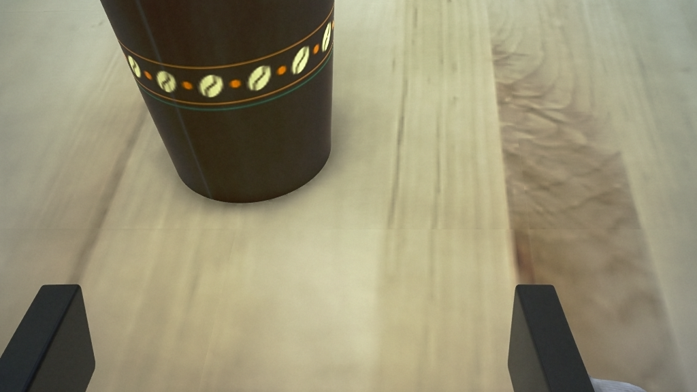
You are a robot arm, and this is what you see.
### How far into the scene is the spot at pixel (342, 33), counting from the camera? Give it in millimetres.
Around 369 millimetres.

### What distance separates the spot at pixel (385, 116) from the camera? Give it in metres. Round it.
I'd estimate 0.32 metres.

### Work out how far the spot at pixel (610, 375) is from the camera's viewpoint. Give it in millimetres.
It's about 229 millimetres away.

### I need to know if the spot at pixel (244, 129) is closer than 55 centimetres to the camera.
yes

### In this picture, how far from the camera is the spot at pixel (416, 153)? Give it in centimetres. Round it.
Maybe 30 centimetres.

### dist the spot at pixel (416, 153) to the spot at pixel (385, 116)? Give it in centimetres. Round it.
They're about 3 centimetres apart.

